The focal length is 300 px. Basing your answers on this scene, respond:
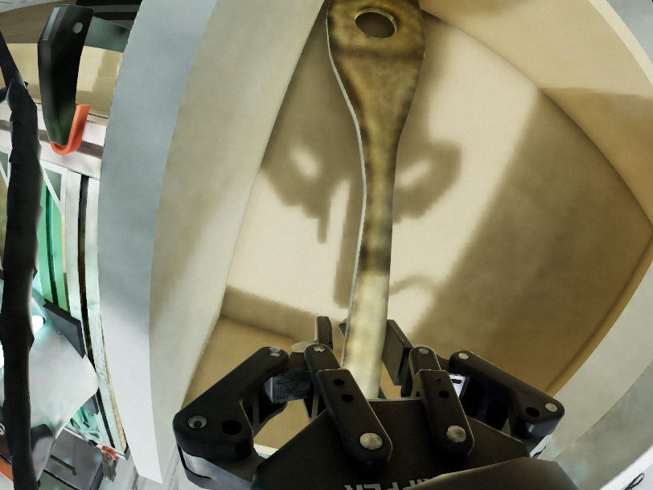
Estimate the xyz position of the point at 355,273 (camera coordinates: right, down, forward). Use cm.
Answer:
(1.5, 1.5, 15.3)

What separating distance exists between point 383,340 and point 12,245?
0.537ft

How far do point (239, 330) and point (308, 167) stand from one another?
15.1cm

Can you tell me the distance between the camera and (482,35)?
0.495 feet

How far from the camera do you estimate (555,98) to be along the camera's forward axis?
172mm

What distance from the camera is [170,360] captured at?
0.108m

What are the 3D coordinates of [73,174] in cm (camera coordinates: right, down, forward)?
(-17.1, -5.3, 14.7)

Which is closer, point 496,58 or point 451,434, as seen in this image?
point 451,434

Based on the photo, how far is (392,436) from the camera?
0.071m

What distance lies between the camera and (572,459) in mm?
78

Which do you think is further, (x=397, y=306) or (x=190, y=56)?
(x=397, y=306)

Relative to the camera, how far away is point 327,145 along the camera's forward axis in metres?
0.197

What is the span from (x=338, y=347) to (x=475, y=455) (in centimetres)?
21.5

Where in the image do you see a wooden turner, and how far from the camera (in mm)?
[367,66], 142 mm

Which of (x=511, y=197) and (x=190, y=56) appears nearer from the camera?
(x=190, y=56)

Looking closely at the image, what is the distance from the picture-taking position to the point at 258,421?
94 millimetres

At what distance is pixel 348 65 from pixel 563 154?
20.3cm

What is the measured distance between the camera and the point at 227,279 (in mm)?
238
